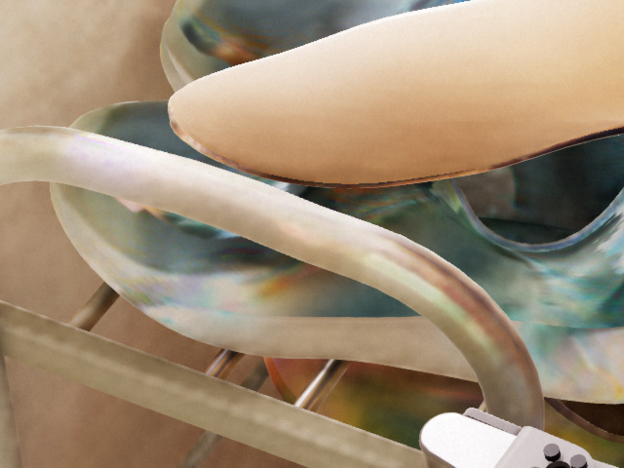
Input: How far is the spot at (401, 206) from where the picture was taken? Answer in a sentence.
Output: I'd estimate 76.1 cm.
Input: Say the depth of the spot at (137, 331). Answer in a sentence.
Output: It's about 101.4 cm away.
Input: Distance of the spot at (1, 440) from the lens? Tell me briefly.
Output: Depth: 86.8 cm.
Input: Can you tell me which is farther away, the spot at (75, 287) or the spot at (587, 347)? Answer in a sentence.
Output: It would be the spot at (75, 287).
